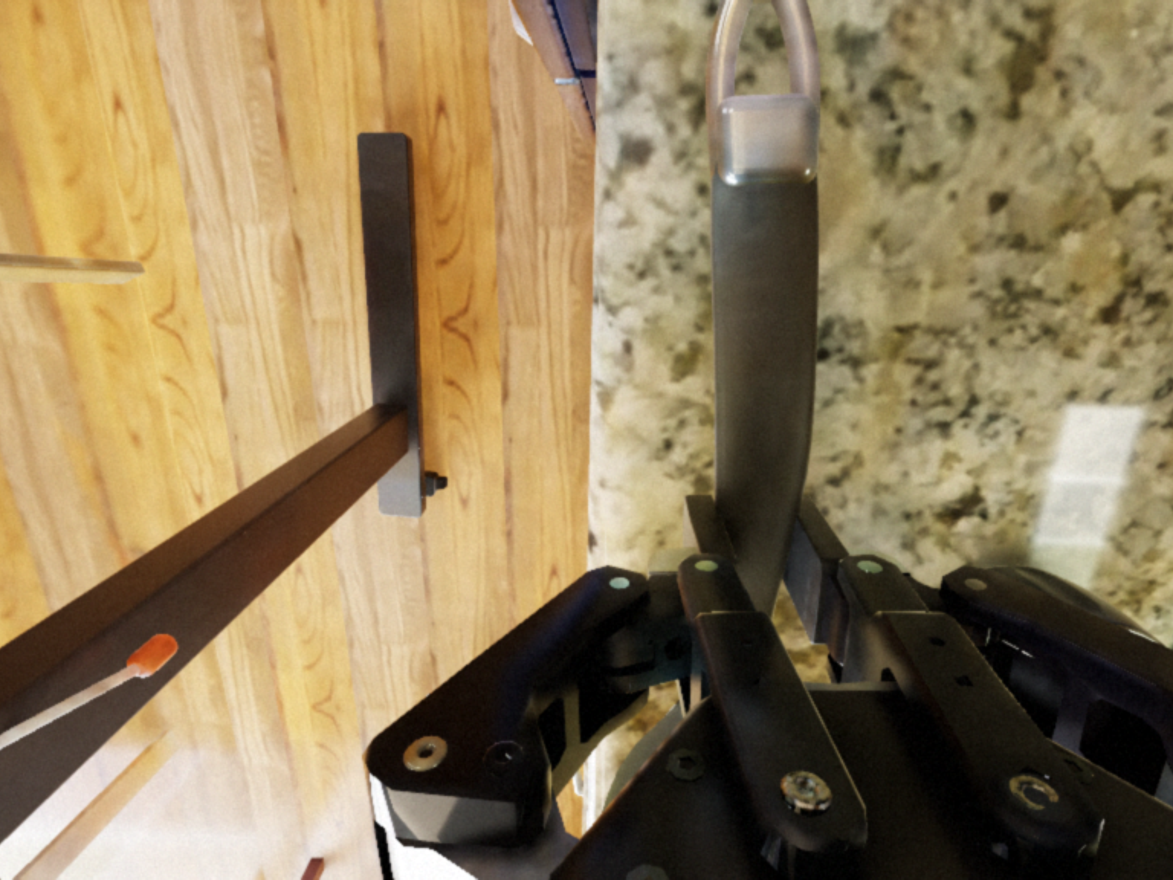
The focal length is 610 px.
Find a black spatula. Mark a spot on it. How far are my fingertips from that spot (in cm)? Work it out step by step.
Where the fingertips would meet: pixel (744, 529), depth ≈ 16.9 cm
Black spatula: pixel (743, 252), depth ≈ 13.2 cm
Ahead = object depth − fingertip depth = 13.2 − 16.9 = -3.7 cm
Right of the fingertips ≈ -0.7 cm
Down from the fingertips ≈ -6.5 cm
Distance = √(ahead² + right² + down²) = √((-3.7)² + (-0.7)² + (-6.5)²) = 7.5 cm
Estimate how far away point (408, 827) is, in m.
0.074
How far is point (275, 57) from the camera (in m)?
0.950
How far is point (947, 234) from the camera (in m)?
0.163
